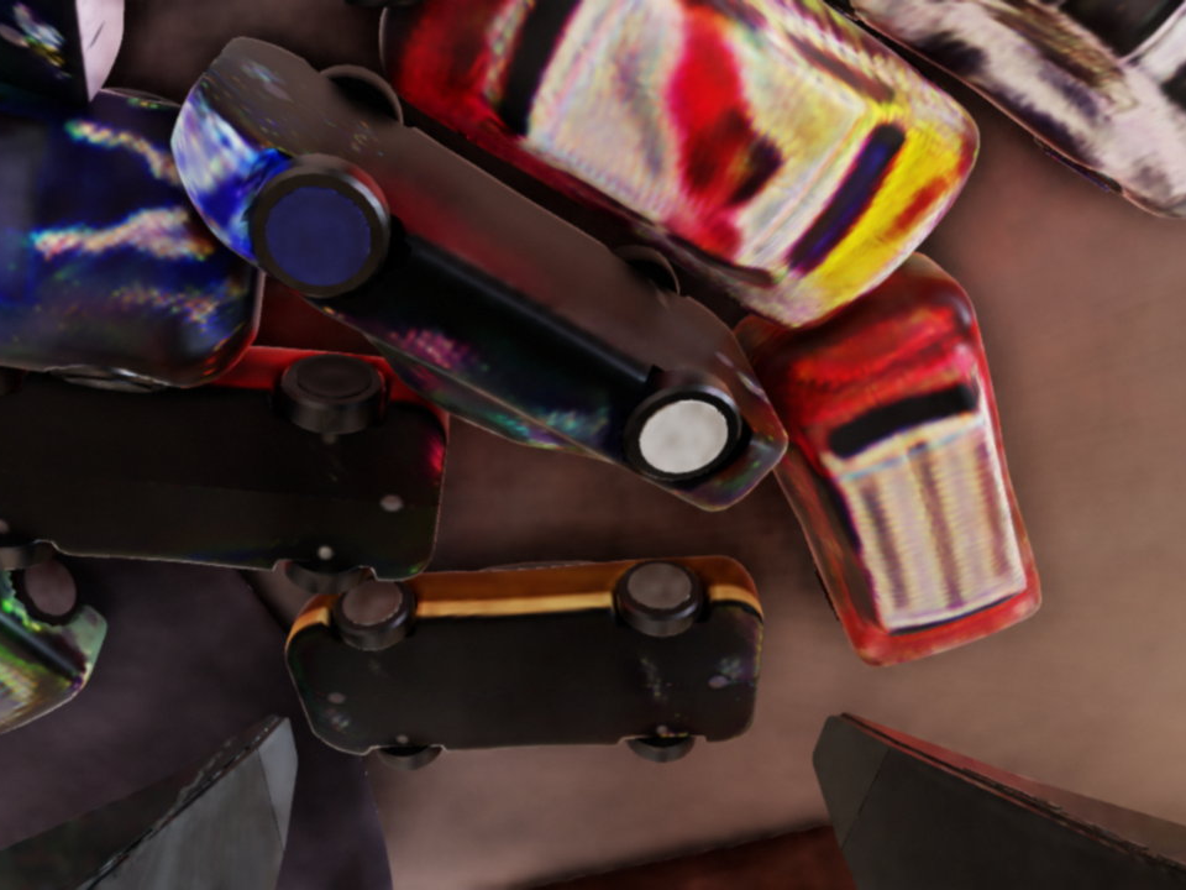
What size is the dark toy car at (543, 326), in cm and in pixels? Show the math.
True size: about 6.4 cm
Opposite edges: (185, 100), (770, 470)
Apparent size = sqrt((770 - 185)^2 + (470 - 100)^2) = 692 px
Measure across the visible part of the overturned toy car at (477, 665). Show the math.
True size: about 6.9 cm
Opposite edges: (290, 672), (760, 656)
Apparent size = sqrt((760 - 290)^2 + (672 - 656)^2) = 470 px
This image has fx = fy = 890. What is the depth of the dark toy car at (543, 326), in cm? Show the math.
Depth = focal length * true size / apparent size = 890 * 6.4 / 692 = 8.2 cm
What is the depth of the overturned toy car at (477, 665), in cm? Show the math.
Depth = focal length * true size / apparent size = 890 * 6.9 / 470 = 13.1 cm
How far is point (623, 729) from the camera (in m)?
0.138
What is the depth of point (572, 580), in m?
0.128
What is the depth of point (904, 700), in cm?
16.8
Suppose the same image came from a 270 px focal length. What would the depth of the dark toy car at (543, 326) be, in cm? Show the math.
Depth = focal length * true size / apparent size = 270 * 6.4 / 692 = 2.5 cm
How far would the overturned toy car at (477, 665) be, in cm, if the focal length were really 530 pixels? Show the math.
Depth = focal length * true size / apparent size = 530 * 6.9 / 470 = 7.8 cm
